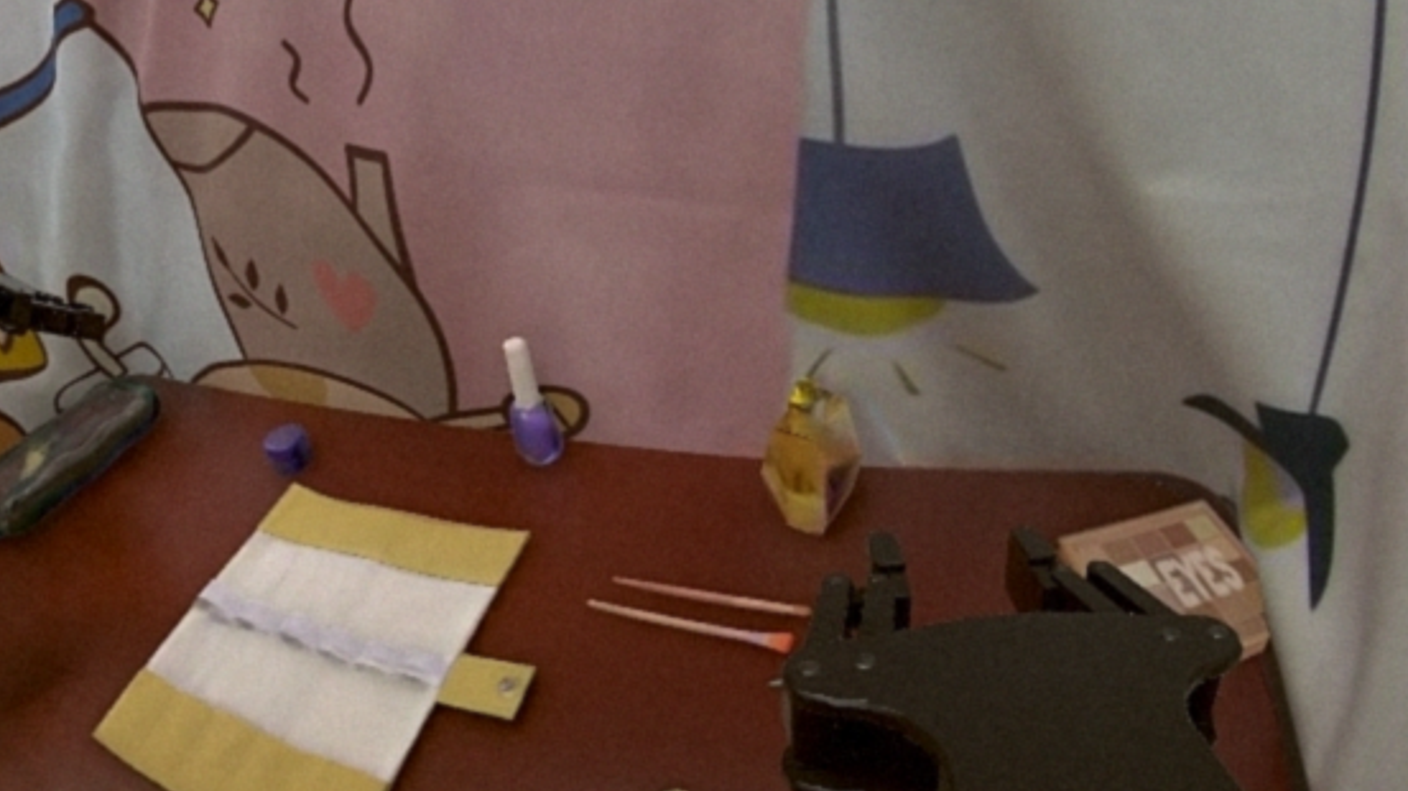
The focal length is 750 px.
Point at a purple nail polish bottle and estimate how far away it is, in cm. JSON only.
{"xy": [529, 424], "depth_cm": 44.4}
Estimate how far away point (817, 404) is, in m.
0.375
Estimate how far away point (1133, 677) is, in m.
0.110
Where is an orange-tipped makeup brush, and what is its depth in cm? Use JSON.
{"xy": [786, 639], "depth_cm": 33.0}
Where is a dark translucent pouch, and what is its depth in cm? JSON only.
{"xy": [1, 506], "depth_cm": 32.7}
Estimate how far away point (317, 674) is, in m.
0.292
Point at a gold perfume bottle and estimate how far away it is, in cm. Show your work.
Location: (830, 460)
Edge pixels: (790, 525), (834, 393)
Apparent span = sqrt((834 - 790)^2 + (525 - 393)^2) = 139 px
Physical span: about 7.8 cm
Distance = focal length * physical span / apparent span = 750 * 7.8 / 139 = 42.1 cm
